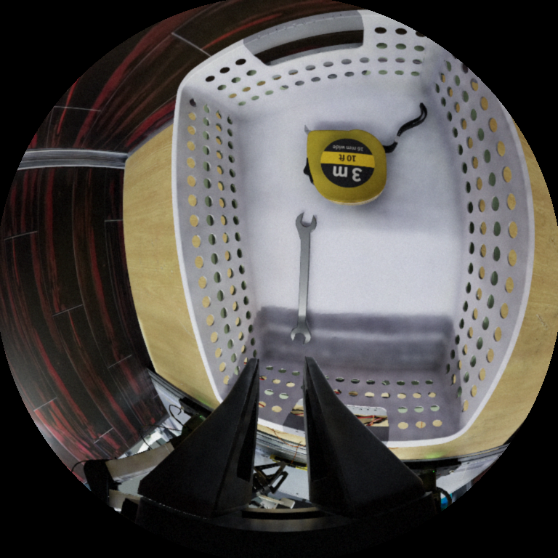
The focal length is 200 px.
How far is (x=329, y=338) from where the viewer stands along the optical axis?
177mm

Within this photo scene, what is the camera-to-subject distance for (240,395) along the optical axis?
0.061 metres

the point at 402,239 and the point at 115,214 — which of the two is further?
the point at 115,214

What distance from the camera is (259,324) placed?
198mm

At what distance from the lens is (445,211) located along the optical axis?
0.109 metres

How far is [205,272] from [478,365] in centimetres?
20.4

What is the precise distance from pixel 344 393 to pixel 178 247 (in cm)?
17.3

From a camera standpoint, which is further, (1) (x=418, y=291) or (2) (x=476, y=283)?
(1) (x=418, y=291)

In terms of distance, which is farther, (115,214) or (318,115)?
(115,214)

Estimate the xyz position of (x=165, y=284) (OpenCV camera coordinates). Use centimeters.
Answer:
(-24.2, 1.2, 36.7)

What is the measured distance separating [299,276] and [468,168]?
0.166 metres

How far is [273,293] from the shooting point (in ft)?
0.624

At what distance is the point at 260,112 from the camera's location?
146 millimetres

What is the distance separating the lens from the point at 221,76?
0.294 ft

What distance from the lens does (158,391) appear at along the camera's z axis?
579mm

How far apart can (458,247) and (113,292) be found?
0.752 m

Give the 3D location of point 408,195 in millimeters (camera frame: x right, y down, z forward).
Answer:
(101, -65, 120)

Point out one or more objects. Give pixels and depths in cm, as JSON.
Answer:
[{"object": "small spanner", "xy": [302, 231], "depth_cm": 15.9}, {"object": "white basket", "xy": [389, 261], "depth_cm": 14.0}]
